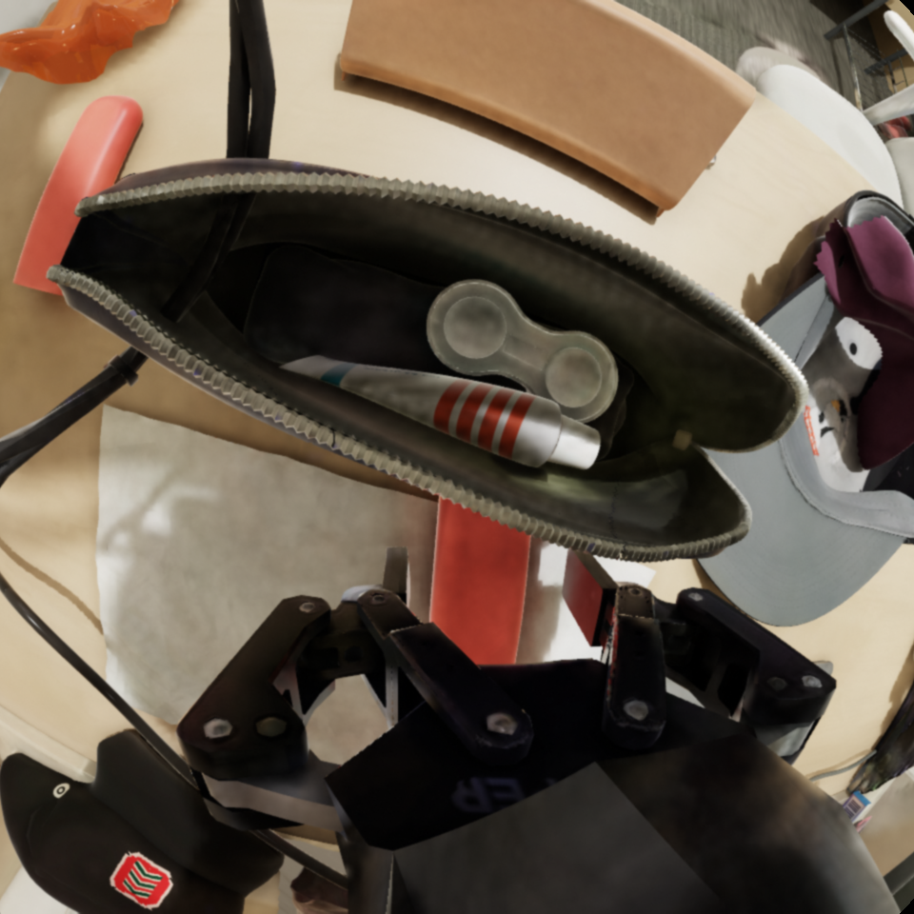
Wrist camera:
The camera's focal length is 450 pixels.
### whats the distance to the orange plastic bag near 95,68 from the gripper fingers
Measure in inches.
~13.1in

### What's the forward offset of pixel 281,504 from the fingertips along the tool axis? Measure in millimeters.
~26mm

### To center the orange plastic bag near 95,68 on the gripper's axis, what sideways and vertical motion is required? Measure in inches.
left: 8.1in, up: 10.2in

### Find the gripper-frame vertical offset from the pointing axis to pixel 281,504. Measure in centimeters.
up: 1.7cm

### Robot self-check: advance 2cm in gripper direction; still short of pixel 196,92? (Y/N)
Y

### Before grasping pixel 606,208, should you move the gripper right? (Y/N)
Y

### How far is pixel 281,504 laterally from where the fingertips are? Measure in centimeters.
left: 8.5cm

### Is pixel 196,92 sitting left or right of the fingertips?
left

